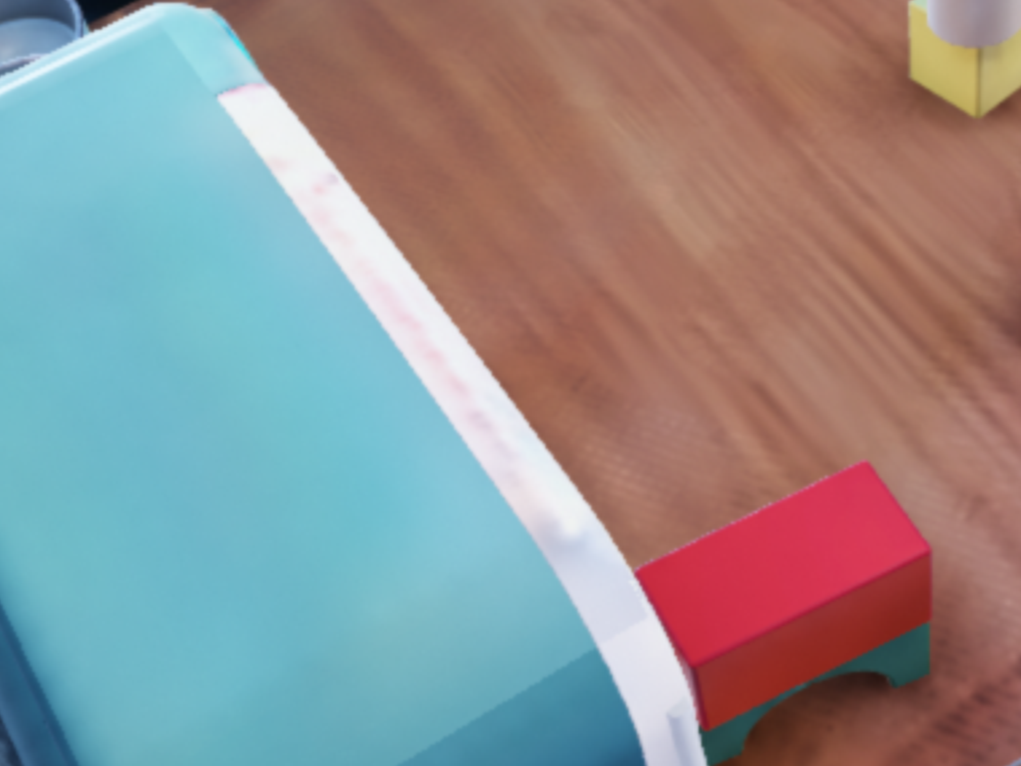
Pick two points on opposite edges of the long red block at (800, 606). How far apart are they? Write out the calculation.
Real size: about 4.0 cm
Edge pixels: (755, 512), (831, 669)
Size in pixels = sqrt((831 - 755)^2 + (669 - 512)^2) = 174 px
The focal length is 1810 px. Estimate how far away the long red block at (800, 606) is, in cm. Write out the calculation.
Distance from the camera = focal length * real size / size in pixels = 1810 * 4.0 / 174 = 41.6 cm
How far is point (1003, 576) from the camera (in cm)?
46.1
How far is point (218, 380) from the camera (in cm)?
32.9
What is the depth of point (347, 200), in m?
0.352
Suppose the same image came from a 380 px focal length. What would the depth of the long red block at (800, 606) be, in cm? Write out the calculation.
Distance from the camera = focal length * real size / size in pixels = 380 * 4.0 / 174 = 8.7 cm
